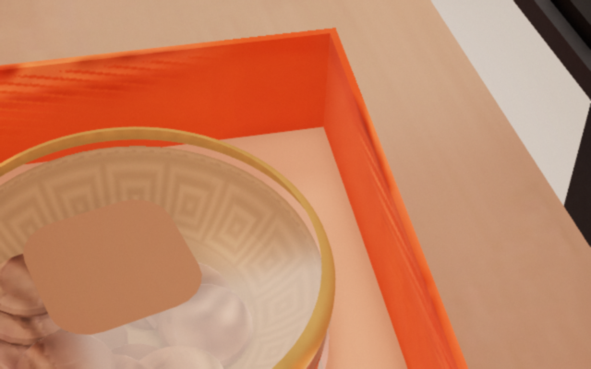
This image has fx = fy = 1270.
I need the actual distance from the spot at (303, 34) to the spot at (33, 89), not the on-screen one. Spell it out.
Eighty-five millimetres
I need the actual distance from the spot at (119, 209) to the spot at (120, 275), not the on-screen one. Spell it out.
Twenty-four millimetres
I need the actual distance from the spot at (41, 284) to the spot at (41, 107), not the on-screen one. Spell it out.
Seventy-nine millimetres
